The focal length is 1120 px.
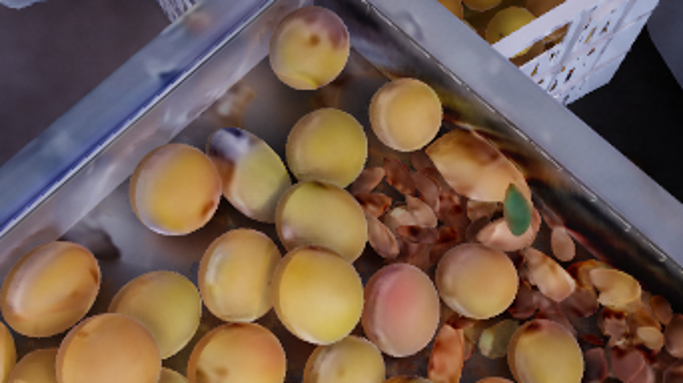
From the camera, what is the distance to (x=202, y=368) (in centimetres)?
49.7

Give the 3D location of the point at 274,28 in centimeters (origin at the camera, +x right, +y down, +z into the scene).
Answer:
(-3.4, -8.3, 56.7)

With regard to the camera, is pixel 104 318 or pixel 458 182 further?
pixel 458 182

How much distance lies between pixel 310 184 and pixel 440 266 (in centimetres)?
7.3

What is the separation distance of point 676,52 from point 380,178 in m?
0.500

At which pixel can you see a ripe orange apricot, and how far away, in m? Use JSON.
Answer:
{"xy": [114, 380], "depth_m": 0.465}

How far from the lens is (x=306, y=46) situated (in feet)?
1.804

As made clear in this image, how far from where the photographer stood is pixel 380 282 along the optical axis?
0.519 metres

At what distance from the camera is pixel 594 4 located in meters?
0.772

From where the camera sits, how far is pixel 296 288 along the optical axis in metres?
0.495

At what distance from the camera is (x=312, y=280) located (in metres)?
0.494

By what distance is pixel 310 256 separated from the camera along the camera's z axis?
19.76 inches

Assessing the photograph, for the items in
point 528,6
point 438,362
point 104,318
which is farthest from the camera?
point 528,6

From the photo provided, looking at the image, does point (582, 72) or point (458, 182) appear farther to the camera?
point (582, 72)

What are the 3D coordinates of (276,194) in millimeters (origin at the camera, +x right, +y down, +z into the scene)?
(-31, 1, 541)

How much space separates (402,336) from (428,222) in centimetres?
5.7

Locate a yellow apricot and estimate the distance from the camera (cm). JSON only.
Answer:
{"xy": [304, 52], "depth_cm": 55.1}

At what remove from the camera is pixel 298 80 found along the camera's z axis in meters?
0.561

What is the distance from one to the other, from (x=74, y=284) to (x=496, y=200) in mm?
201
